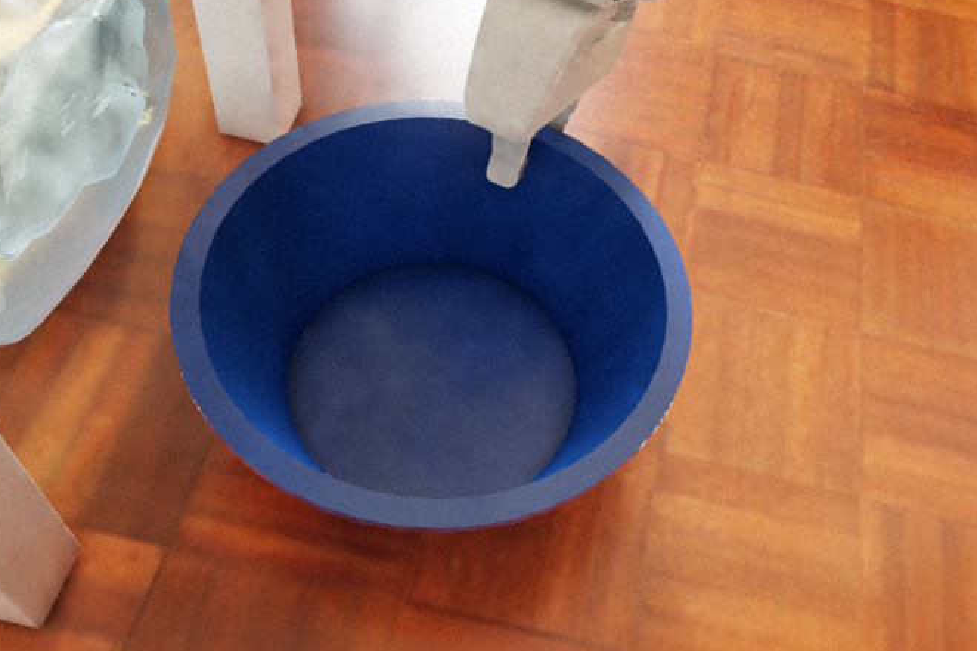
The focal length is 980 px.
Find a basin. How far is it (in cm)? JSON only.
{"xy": [557, 304], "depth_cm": 62.3}
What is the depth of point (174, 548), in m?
0.522
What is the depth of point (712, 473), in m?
0.591
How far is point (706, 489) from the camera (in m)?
0.585
